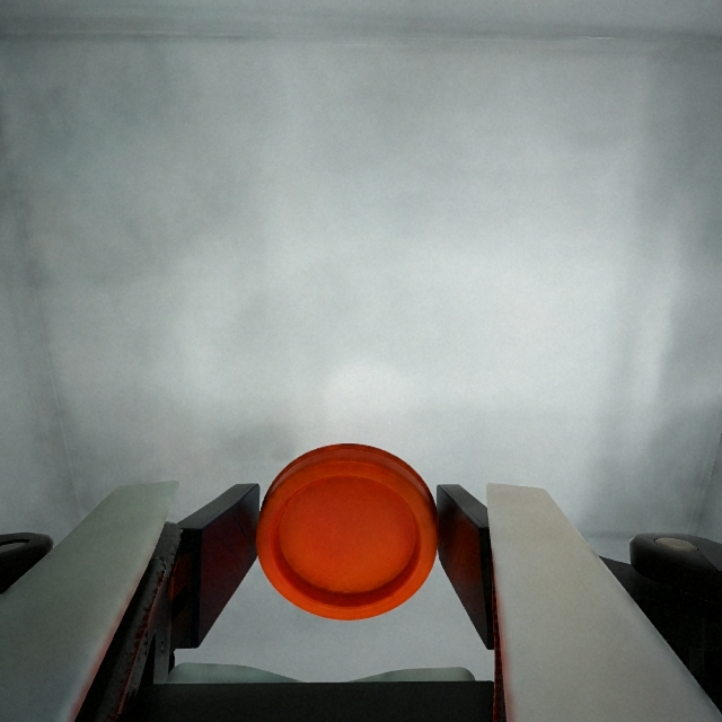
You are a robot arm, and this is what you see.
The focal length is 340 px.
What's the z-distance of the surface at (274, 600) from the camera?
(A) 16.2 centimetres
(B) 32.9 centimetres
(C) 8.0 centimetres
A
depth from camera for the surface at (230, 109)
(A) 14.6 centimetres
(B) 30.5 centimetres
A
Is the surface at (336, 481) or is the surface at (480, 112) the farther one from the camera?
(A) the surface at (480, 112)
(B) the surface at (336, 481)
A
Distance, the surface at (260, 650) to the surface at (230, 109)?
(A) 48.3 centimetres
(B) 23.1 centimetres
B
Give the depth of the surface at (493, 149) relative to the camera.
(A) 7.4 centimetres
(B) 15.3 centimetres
B
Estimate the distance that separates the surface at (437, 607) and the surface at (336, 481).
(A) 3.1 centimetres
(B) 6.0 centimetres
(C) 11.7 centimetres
C
